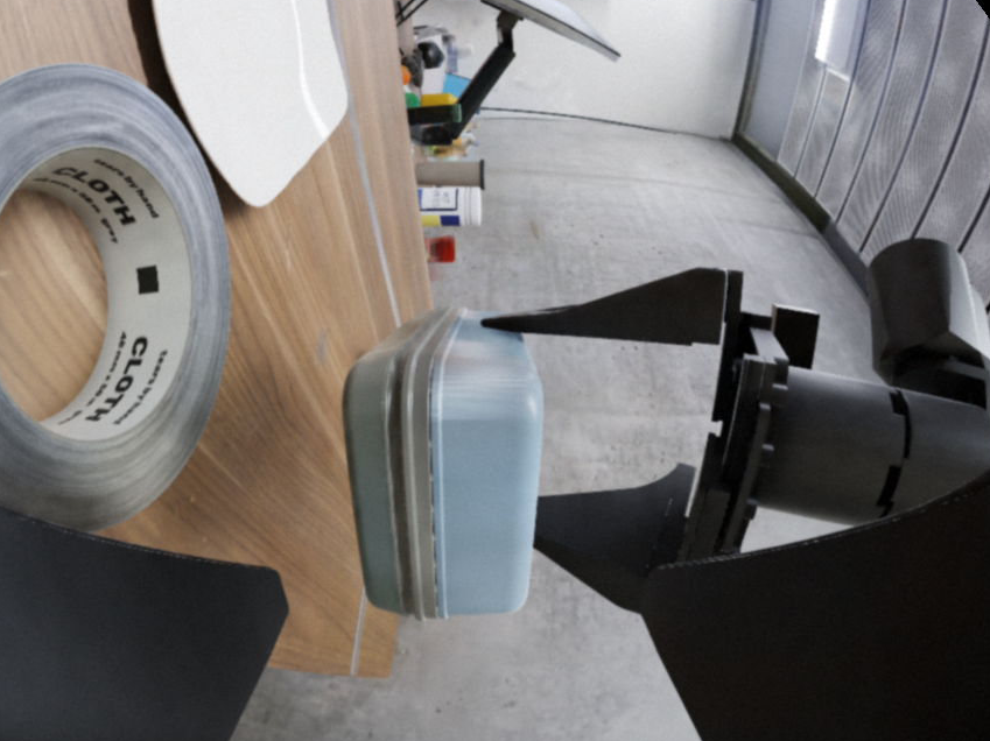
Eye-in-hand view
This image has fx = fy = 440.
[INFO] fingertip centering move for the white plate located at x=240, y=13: Left by 13cm; up by 23cm
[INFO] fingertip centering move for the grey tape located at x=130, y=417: Left by 11cm; up by 2cm
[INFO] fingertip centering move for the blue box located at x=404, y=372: Left by 1cm; up by 4cm
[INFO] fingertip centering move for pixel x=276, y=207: Left by 13cm; up by 10cm
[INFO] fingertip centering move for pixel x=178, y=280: Left by 10cm; up by 6cm
